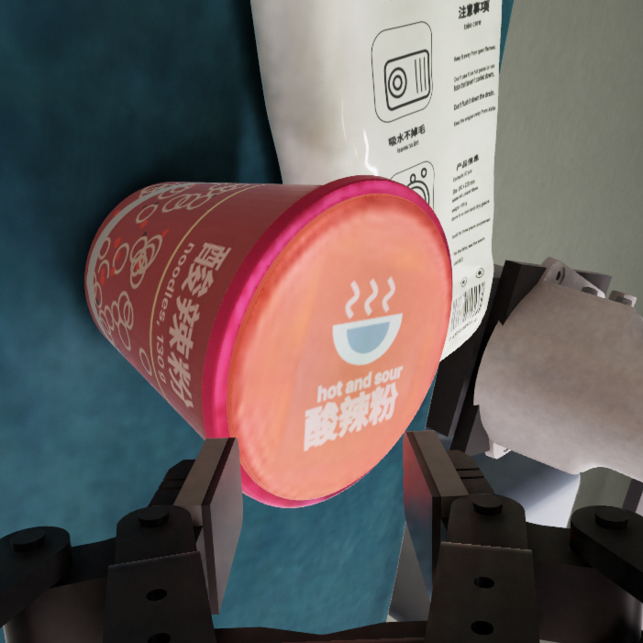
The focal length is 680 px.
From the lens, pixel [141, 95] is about 28.3 cm away.
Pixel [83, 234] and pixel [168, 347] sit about 8.6 cm from each other.
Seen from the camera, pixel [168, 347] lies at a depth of 22.6 cm.
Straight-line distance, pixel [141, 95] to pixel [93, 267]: 7.3 cm.
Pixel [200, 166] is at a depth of 31.3 cm.
